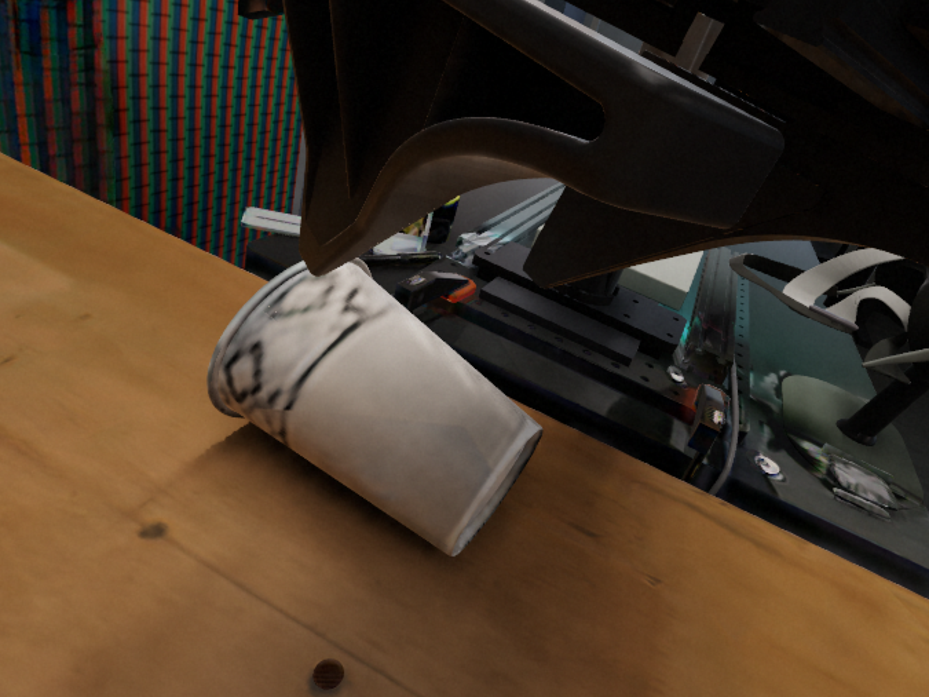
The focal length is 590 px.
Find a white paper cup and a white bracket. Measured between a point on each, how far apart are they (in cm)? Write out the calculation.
White paper cup: pixel (421, 471), depth: about 17.4 cm
White bracket: pixel (289, 227), depth: about 54.3 cm
Difference in the image plane: about 21.6 cm
Depth difference = 54.3 - 17.4 = 36.9 cm
Straight-line distance = sqrt(difference in the image plane^2 + depth difference^2) = sqrt(21.6^2 + 36.9^2) = 42.8 cm
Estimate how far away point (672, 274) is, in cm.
64.0
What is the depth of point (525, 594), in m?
0.19
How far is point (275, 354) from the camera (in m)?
0.18
